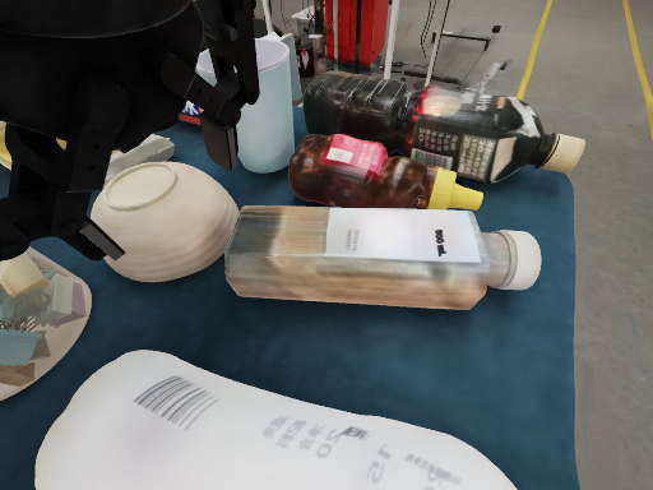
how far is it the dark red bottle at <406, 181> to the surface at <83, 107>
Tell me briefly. It comes to 19.1cm.
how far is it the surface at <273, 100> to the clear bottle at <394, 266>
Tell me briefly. It comes to 18.2cm.
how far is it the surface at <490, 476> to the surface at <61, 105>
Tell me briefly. It comes to 19.7cm.
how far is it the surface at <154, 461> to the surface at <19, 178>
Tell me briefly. It comes to 12.2cm.
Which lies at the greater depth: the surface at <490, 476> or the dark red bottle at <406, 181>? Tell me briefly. That would be the dark red bottle at <406, 181>.
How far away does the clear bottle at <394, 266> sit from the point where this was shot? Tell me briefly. Estimated at 15.7cm.
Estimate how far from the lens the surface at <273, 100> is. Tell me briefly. 23.3cm.
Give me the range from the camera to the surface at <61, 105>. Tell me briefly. Looks like 8.7cm.
